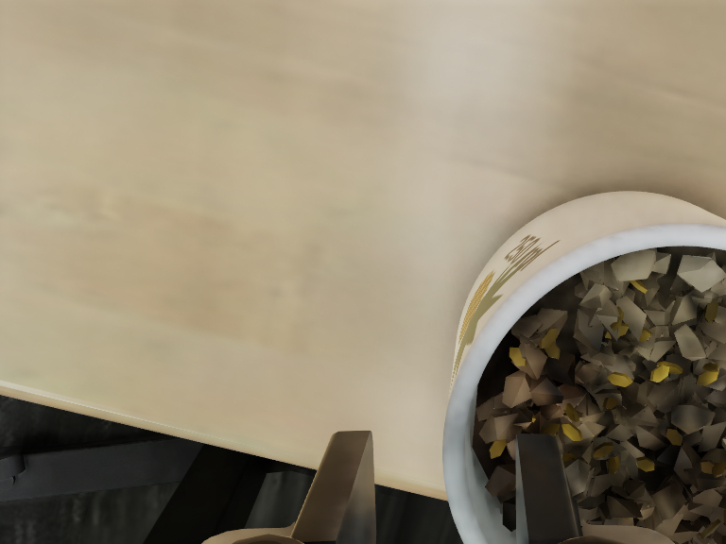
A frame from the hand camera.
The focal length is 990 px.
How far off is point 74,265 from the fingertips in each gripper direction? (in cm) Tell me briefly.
Approximately 8.4 cm left, 2.2 cm up and 6.7 cm forward.
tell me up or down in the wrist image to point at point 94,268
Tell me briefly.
Nudge it up.
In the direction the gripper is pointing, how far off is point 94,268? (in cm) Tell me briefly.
Point 94,268 is 6.7 cm ahead.
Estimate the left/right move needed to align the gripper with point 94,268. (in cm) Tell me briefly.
Looks like 8.0 cm left.
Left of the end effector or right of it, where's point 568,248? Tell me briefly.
Confirmed: right.
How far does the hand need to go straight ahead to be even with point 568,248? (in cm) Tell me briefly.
Something like 2.0 cm.
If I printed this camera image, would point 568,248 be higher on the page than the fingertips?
Yes.
